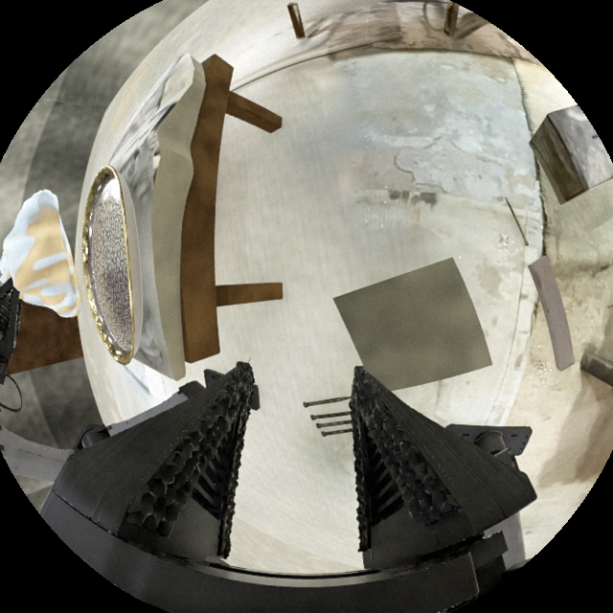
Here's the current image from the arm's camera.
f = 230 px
Input: What's the distance from my viewpoint to the low brown wooden table @ (198,281) in centimeters?
Output: 27.6 centimetres.
Input: What's the distance from my viewpoint to the round silver plate @ (106,225) in centimeters?
Output: 25.5 centimetres.
Input: What's the distance from my viewpoint to the spot at pixel (556,291) in centimeters?
Output: 22.4 centimetres.
